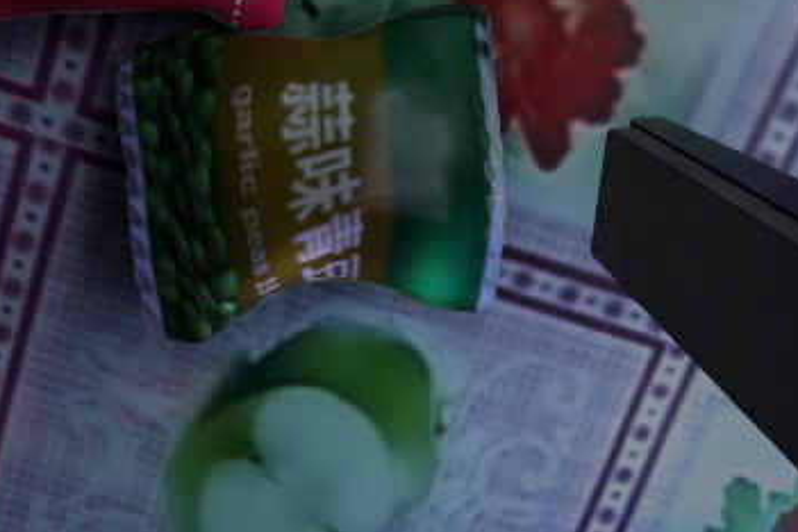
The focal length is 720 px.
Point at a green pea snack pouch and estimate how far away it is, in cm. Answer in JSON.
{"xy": [258, 126], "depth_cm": 10.8}
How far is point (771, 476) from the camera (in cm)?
14.6
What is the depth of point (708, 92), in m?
0.129
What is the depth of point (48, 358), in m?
0.136
